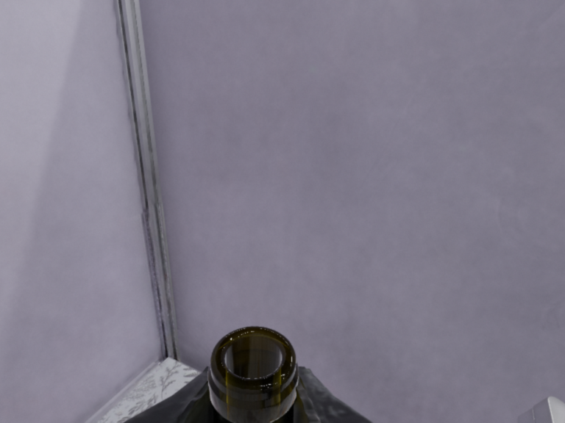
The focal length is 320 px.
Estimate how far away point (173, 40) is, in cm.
55.1
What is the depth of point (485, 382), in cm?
47.2
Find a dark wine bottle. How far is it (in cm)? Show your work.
Position in the image: (251, 380)
Edges: (207, 374), (298, 374)
Size in the image = 298 - 207 = 91 px
Actual size ~ 2.8 cm
Depth = focal length * actual size / size in the image = 320 * 2.8 / 91 = 9.8 cm
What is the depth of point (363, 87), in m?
0.431
